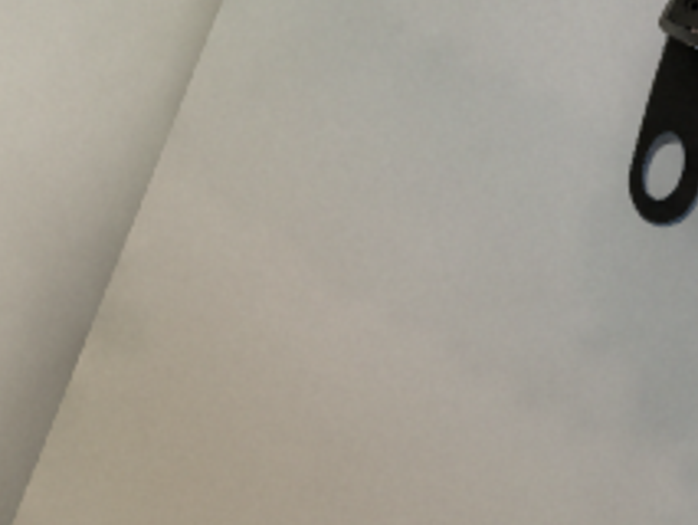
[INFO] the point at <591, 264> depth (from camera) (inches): 20.4
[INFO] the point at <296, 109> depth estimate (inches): 22.7
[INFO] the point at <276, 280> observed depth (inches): 21.9
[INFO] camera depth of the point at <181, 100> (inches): 23.4
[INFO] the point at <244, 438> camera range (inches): 21.3
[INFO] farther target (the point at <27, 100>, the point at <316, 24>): point at <316, 24>
